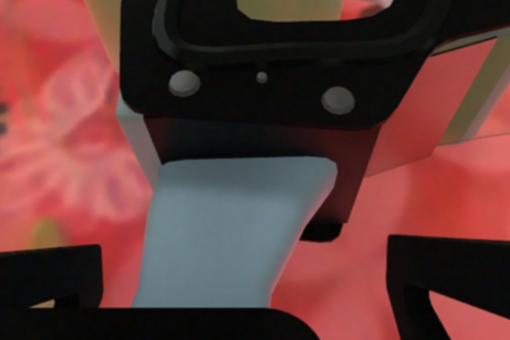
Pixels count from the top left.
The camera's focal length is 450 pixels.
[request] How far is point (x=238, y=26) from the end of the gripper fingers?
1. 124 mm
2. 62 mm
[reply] 2
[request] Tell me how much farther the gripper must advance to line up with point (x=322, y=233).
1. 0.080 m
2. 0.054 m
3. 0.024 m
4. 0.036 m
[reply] 4
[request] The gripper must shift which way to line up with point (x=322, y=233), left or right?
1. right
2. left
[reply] 1
